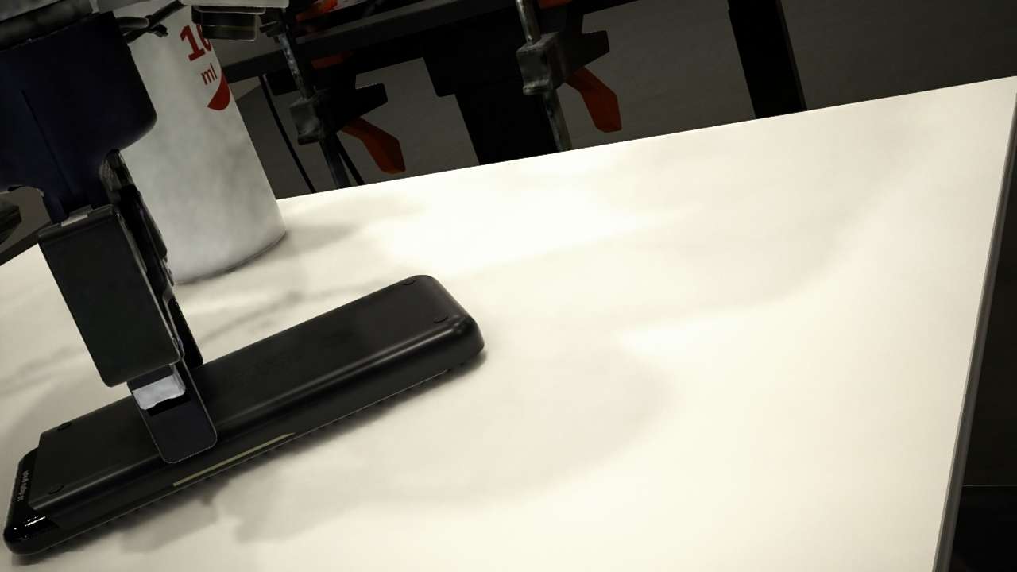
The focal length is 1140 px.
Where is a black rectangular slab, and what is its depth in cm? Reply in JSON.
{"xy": [253, 400], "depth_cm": 46.0}
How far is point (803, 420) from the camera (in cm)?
36.2
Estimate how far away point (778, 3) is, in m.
1.870
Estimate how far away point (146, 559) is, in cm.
41.3
